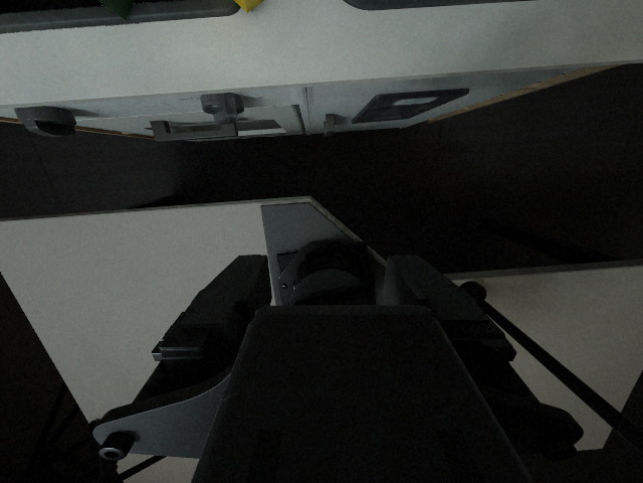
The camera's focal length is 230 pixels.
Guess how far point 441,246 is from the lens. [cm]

83.4 cm

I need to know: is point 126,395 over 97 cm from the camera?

Nope

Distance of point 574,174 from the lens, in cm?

76.6 cm

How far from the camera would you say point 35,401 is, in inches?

40.0 in

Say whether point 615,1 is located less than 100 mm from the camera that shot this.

Nope

